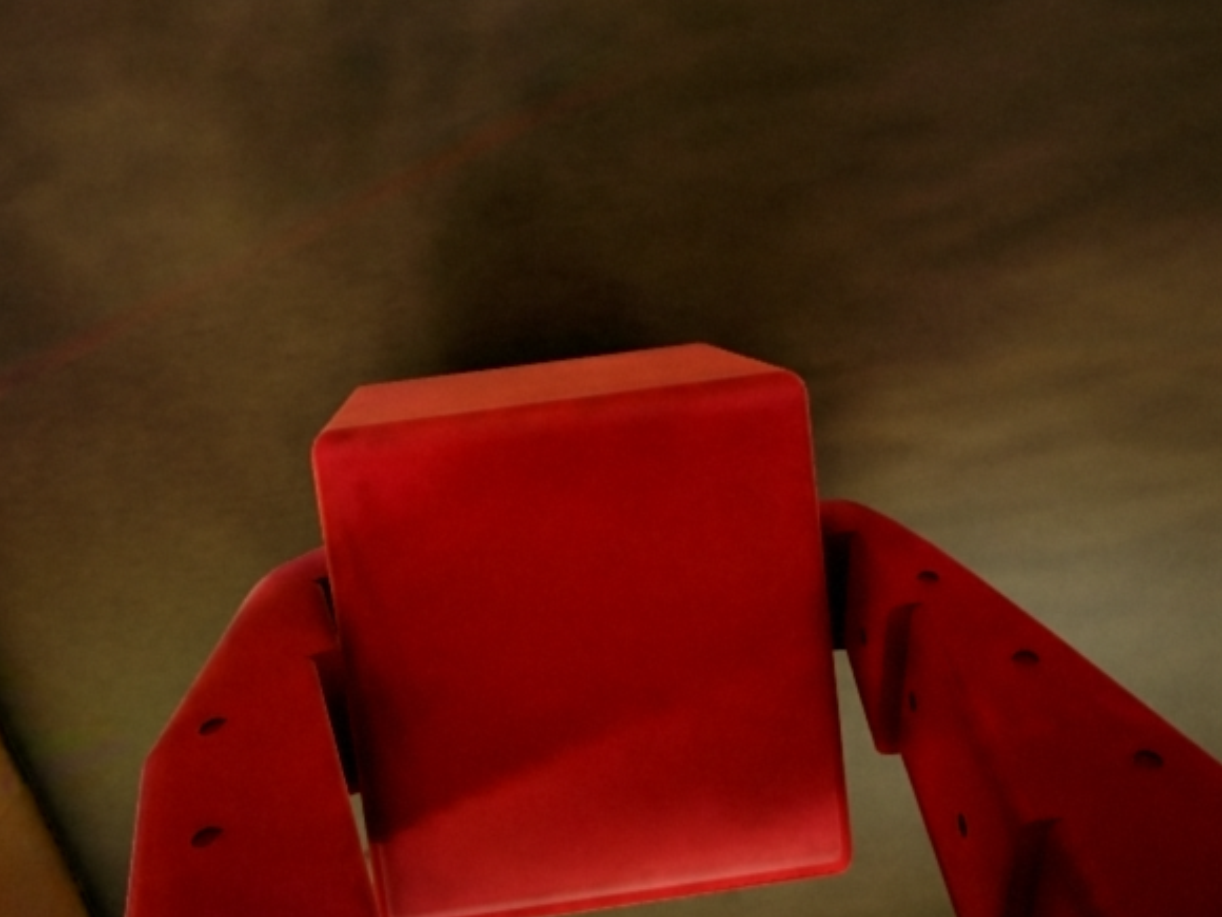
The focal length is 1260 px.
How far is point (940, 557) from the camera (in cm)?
9.1
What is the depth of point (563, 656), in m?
0.090
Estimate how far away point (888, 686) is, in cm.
8.9
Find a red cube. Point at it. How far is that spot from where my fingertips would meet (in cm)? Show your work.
Where the fingertips would meet: pixel (597, 534), depth ≈ 10.8 cm
Red cube: pixel (666, 650), depth ≈ 9.1 cm
Forward = object depth - fingertip depth = 9.1 - 10.8 = -1.7 cm
Right of the fingertips ≈ 0.4 cm
Down from the fingertips ≈ 0.6 cm
Straight-line distance = √(forward² + right² + down²) = √((-1.7)² + 0.4² + 0.6²) = 1.8 cm
